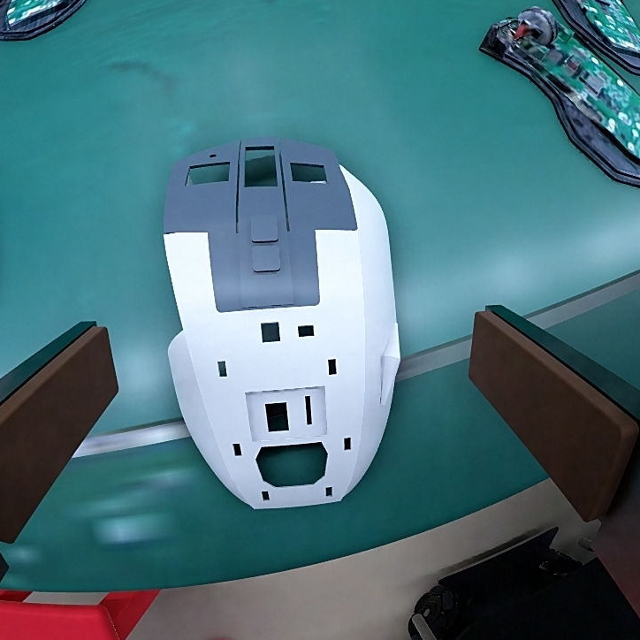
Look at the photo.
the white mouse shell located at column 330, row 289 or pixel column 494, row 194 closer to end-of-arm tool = the white mouse shell located at column 330, row 289
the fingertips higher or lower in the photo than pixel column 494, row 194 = lower
